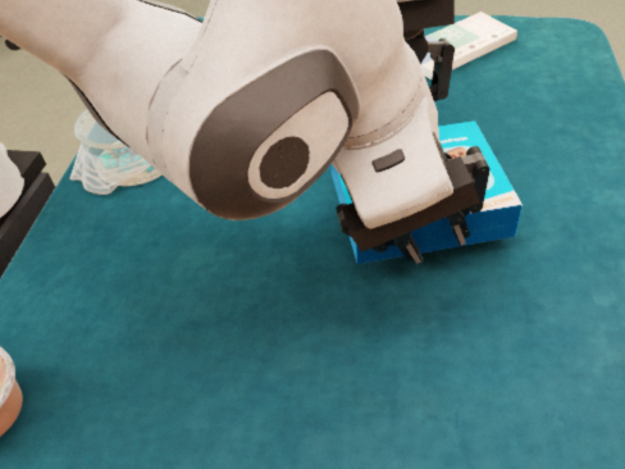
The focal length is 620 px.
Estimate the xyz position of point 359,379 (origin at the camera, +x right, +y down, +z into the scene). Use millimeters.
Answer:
(42, 128, 550)

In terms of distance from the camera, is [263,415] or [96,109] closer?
[96,109]

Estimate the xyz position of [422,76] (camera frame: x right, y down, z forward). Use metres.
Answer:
(0.073, -0.106, 0.411)

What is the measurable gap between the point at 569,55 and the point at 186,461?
73.6 cm

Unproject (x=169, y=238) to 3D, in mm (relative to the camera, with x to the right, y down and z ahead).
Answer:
(-156, 5, 693)

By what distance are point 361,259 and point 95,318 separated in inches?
10.57

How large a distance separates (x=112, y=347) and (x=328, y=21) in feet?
1.312

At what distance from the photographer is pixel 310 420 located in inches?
20.81

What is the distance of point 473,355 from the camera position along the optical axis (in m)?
0.555

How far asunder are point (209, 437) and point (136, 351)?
119 mm

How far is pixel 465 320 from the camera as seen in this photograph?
0.581 meters

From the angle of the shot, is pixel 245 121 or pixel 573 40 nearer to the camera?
pixel 245 121

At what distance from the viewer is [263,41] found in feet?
1.061

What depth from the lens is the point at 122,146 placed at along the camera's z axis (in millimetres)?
712

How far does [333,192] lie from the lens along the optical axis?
719 mm

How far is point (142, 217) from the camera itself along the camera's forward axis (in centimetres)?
72.1

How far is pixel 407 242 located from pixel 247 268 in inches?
7.14

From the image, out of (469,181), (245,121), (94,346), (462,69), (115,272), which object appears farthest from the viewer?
(462,69)

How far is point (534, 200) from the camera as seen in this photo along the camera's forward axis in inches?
26.75

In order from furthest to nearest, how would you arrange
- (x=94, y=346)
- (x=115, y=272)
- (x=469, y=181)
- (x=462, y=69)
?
(x=462, y=69)
(x=115, y=272)
(x=94, y=346)
(x=469, y=181)

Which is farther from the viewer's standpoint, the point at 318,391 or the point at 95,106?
the point at 318,391

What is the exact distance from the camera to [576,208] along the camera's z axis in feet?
2.183

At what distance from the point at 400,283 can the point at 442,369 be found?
0.339 ft
